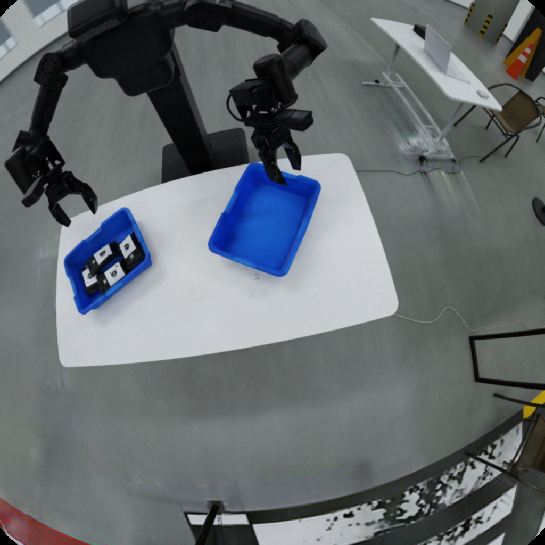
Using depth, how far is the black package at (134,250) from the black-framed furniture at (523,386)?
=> 196.0 cm
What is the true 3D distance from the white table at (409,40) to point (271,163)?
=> 191.8 cm
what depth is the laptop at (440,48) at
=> 95.3 cm
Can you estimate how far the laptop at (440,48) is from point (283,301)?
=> 187.4 cm
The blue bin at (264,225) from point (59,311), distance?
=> 83.4 cm
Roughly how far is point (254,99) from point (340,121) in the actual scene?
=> 176.0 cm
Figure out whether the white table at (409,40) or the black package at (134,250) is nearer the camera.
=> the black package
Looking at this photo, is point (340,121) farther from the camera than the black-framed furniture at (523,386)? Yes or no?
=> yes
